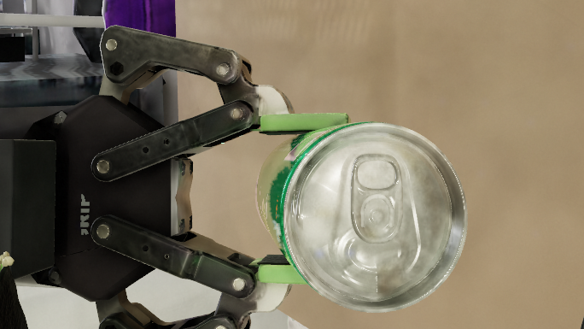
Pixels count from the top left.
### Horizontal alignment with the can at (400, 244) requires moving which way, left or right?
Right

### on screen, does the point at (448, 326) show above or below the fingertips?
Below

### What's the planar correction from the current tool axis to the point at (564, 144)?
6.4 inches right; 6.3 inches down

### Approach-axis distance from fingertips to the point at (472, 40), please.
14.9 inches

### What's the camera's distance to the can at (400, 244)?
7.5 inches

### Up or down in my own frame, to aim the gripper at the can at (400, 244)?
Down

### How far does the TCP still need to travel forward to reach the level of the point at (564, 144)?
11.6 inches

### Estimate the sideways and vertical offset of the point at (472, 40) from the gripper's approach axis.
4.6 inches right; 4.8 inches down

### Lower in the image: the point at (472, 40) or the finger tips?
The finger tips

